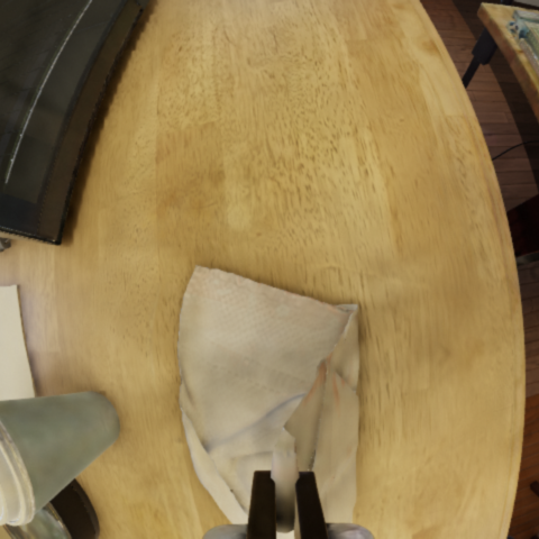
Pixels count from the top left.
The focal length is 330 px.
What is the fingertip distance to the white paper near <7, 352> in inches?
Answer: 14.2
What is the fingertip distance to the green cup near <62, 448> in inches?
Answer: 6.8
